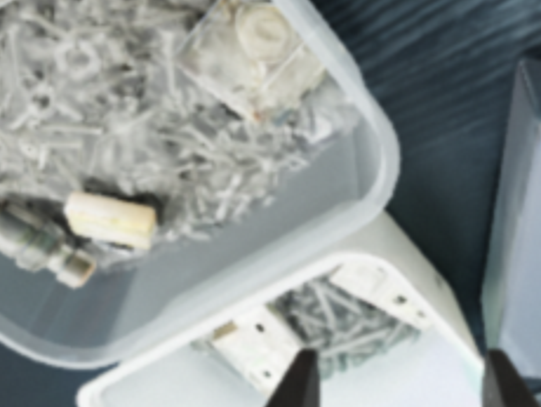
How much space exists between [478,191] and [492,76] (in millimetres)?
54

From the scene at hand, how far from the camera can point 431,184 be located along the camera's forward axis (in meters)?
0.27

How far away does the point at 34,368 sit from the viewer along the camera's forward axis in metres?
0.39

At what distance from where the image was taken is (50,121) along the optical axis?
23.8 centimetres

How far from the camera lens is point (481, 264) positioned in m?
0.29

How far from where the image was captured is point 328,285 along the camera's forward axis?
29.4 centimetres

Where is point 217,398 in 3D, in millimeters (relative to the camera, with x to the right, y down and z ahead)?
(-27, 105, 343)

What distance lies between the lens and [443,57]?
23.3cm

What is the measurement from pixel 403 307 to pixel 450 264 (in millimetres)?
31

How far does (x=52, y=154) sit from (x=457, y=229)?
0.17 meters

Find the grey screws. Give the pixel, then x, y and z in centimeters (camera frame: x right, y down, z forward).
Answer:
(189, 198), at (-3.1, -0.1, 26.5)

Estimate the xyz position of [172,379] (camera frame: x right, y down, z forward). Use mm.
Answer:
(-47, 90, 329)

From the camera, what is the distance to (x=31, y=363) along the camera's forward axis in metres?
0.39

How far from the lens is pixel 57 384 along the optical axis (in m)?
0.40
